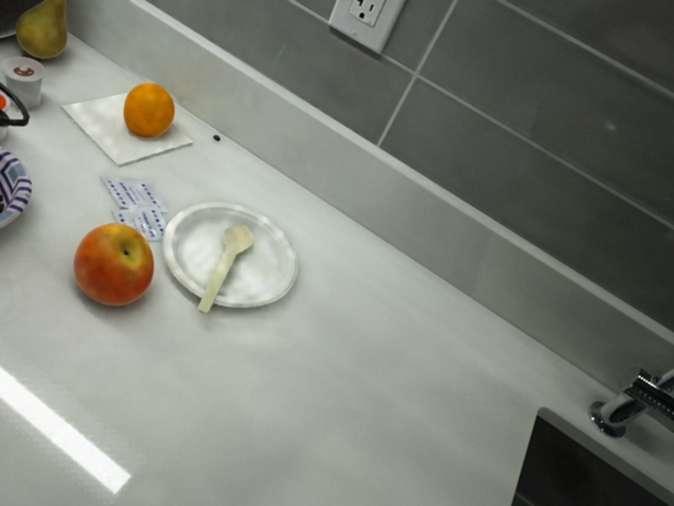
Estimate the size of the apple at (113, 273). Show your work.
True size ≈ 7.7 cm
Edges: (113, 222), (113, 304)
Apparent size = 304 - 222 = 82 px
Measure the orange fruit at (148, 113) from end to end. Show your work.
True size ≈ 6.7 cm
Edges: (148, 83), (148, 138)
Apparent size = 138 - 83 = 55 px
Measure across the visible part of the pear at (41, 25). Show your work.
True size ≈ 7.0 cm
Edges: (41, 2), (41, 58)
Apparent size = 58 - 2 = 56 px
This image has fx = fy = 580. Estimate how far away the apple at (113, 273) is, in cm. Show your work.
Depth = focal length · true size / apparent size = 580 · 7.7 / 82 = 54.5 cm
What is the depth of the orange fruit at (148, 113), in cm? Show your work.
Depth = focal length · true size / apparent size = 580 · 6.7 / 55 = 70.7 cm
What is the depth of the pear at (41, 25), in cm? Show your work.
Depth = focal length · true size / apparent size = 580 · 7.0 / 56 = 72.5 cm
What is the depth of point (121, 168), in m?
0.692
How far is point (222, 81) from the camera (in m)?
0.750
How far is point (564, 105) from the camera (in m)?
0.571
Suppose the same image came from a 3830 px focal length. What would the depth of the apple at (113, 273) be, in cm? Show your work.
Depth = focal length · true size / apparent size = 3830 · 7.7 / 82 = 359.6 cm
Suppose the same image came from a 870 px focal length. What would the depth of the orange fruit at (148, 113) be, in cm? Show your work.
Depth = focal length · true size / apparent size = 870 · 6.7 / 55 = 106.0 cm
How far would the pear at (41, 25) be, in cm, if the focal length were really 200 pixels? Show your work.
Depth = focal length · true size / apparent size = 200 · 7.0 / 56 = 25.0 cm
